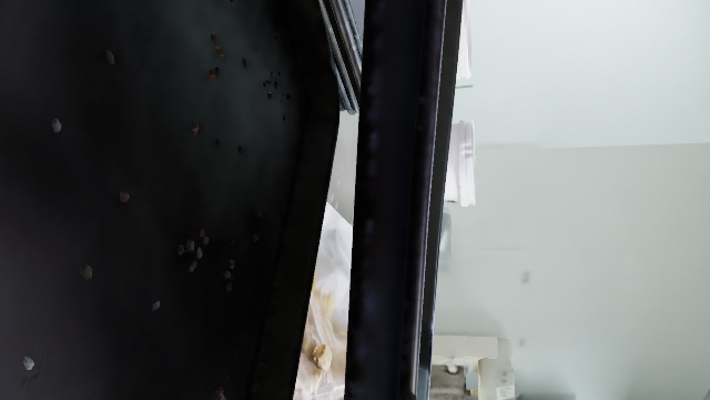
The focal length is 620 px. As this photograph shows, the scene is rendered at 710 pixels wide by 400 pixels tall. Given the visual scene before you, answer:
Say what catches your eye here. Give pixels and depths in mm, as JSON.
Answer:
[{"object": "black baking tray", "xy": [405, 187], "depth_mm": 205}]

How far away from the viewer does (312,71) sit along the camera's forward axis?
1.703ft

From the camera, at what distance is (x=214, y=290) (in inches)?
13.64

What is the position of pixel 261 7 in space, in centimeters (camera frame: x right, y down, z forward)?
(-6.4, -13.2, 42.8)

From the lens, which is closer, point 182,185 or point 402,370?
point 402,370

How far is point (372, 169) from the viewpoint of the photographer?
0.21 metres

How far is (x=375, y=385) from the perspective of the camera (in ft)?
0.73

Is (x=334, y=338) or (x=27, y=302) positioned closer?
(x=27, y=302)

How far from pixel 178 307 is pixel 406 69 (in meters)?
0.17

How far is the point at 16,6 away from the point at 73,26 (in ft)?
0.10

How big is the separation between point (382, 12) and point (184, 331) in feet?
0.63

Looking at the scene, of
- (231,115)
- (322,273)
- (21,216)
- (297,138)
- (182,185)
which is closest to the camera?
(21,216)

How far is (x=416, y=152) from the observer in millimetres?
196

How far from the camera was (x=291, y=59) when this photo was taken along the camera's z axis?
0.49 m

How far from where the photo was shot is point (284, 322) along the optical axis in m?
0.42

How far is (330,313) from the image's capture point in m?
0.71

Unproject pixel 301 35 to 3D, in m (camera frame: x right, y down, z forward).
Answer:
(-0.042, -0.129, 0.490)

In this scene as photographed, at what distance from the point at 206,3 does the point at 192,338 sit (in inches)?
7.10
